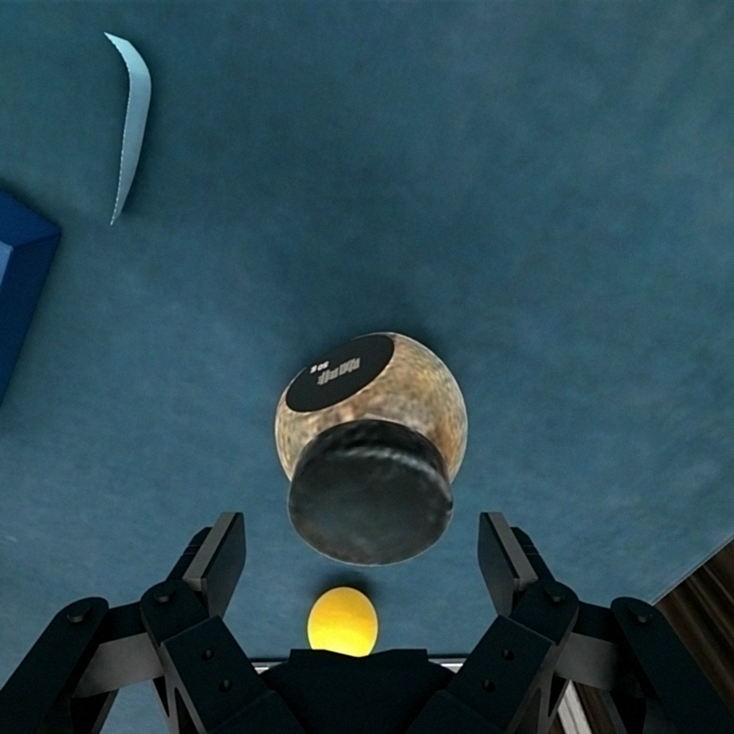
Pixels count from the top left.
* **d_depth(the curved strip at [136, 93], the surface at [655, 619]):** 71 mm
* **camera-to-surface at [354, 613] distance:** 306 mm
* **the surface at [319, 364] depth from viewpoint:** 223 mm
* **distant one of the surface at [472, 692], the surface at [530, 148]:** the surface at [530, 148]
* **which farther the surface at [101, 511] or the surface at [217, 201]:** the surface at [101, 511]
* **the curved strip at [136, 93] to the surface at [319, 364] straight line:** 137 mm
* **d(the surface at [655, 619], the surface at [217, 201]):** 223 mm
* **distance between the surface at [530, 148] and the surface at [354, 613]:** 303 mm
